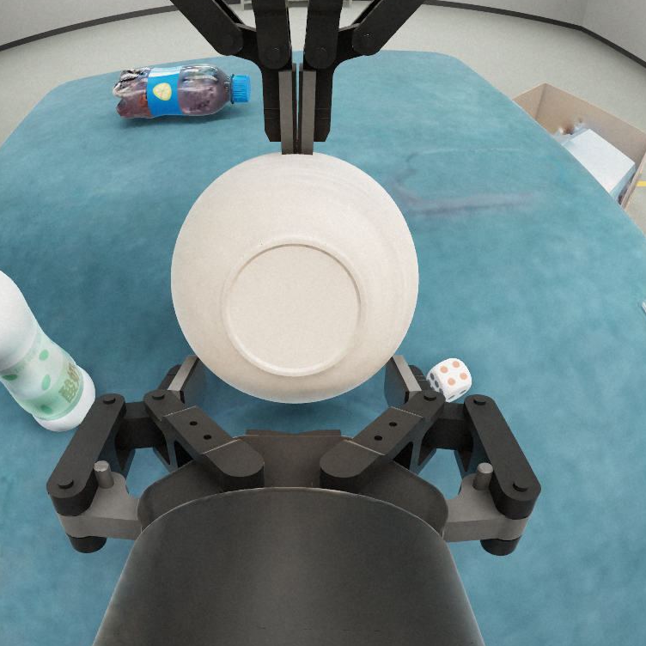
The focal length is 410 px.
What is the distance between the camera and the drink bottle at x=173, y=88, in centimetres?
34.5
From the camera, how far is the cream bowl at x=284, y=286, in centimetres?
13.6
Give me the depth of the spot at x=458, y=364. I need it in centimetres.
20.5
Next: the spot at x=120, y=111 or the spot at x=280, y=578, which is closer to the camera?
spot at x=280, y=578
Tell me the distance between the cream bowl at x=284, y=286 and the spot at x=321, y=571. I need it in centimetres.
9.7
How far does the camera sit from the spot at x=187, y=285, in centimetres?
14.4
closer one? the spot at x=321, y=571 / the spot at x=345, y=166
spot at x=321, y=571
